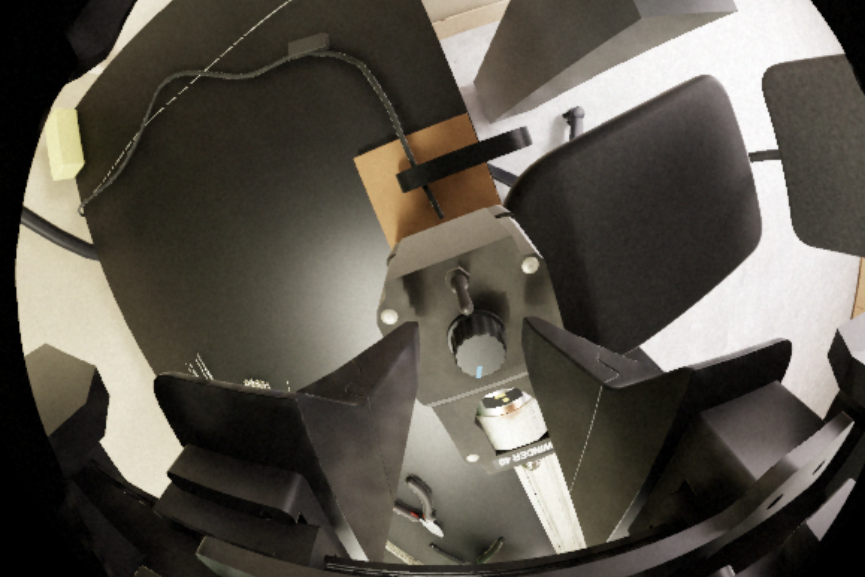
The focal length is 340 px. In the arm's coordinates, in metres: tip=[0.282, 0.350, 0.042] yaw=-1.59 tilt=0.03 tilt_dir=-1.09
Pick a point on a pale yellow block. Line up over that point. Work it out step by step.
Pale yellow block: pixel (75, 166)
Where the gripper would land: (469, 324)
Gap right in the picture ≈ -0.374 m
Gap up in the picture ≈ 0.100 m
Picture right, in the arm's axes = (cos(yaw), sin(yaw)) = (cos(-1.59), sin(-1.59)) = (-0.019, -1.000)
Picture up, in the arm's axes = (-sin(yaw), cos(yaw)) = (1.000, -0.019)
Move = gap right · picture right + gap up · picture up = -0.374 · (-0.019, -1.000) + 0.100 · (1.000, -0.019) = (0.107, 0.372) m
Goal = tip + move = (0.282, 0.350) + (0.107, 0.372) = (0.389, 0.722) m
Length of the move = √(0.107² + 0.372²) = 0.387 m
Already lined up (within 0.02 m)? 0.387 ≥ 0.02, so no
